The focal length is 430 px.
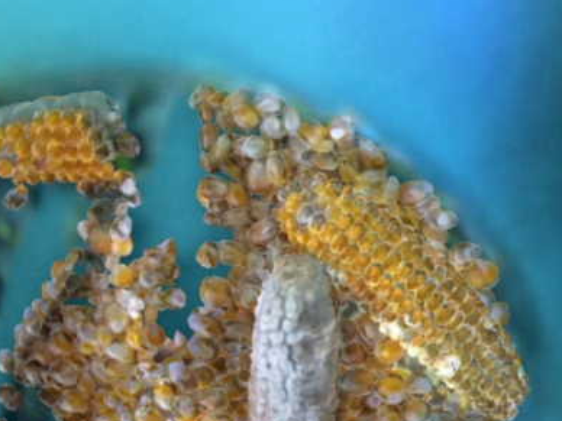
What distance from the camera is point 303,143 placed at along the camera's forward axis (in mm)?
148

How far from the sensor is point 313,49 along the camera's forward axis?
4.64 inches

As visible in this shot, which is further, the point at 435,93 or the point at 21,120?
the point at 21,120

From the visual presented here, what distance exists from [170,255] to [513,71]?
0.125 m

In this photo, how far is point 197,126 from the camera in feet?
0.506

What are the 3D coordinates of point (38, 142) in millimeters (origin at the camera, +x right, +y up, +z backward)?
(-79, 23, -122)

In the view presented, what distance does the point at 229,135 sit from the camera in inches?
5.73

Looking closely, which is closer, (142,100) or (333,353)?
(333,353)

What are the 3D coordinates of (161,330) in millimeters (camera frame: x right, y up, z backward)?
(-44, -44, -149)

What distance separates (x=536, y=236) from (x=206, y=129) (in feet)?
0.367

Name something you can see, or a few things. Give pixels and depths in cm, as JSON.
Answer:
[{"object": "long pale bare cob", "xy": [293, 384], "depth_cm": 11.0}, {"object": "slim yellow cob", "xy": [365, 230], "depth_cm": 11.4}, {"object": "short orange corn cob", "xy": [6, 142], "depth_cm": 12.0}]

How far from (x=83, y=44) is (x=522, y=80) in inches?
5.36

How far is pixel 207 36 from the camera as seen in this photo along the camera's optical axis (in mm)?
129

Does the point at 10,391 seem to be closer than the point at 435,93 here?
No

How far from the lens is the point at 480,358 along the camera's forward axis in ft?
0.350

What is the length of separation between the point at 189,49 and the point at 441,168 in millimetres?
92

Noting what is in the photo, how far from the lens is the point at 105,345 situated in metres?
0.131

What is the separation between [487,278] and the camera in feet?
0.428
